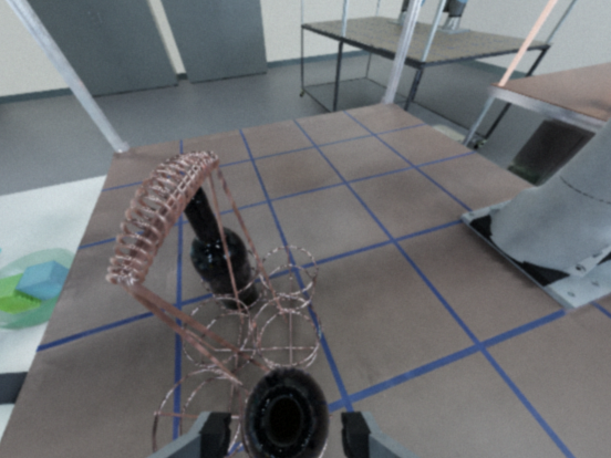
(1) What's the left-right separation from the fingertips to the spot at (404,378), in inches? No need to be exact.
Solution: right by 7 inches
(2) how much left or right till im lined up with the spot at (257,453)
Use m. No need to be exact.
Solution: left by 0.02 metres
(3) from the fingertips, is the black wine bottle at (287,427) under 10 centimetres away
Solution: no
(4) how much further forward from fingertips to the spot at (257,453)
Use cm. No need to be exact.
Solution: 4 centimetres
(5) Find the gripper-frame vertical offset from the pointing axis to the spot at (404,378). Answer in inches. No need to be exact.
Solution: down by 3 inches
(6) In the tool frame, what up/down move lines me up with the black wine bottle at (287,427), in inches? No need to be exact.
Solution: down by 5 inches
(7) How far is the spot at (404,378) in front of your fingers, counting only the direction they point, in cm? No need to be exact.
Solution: 22 centimetres
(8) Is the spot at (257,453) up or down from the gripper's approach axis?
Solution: down
